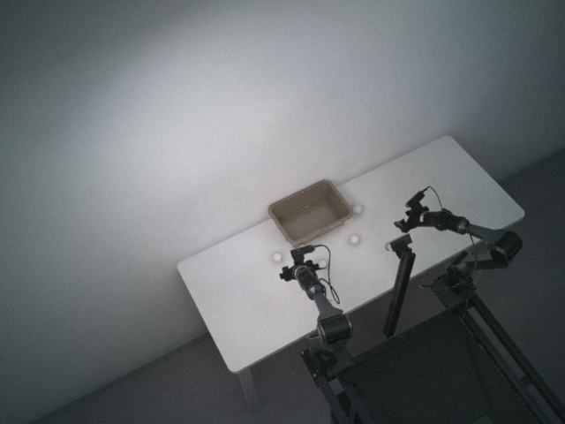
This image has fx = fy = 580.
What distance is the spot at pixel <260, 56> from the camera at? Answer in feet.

Maybe 5.9 feet.

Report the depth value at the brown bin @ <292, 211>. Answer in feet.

Roughly 8.2 feet.

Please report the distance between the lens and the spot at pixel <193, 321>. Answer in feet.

Looks like 9.4 feet.

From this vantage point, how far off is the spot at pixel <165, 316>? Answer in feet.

Somewhere near 8.8 feet.

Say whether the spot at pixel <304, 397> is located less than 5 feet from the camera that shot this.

no

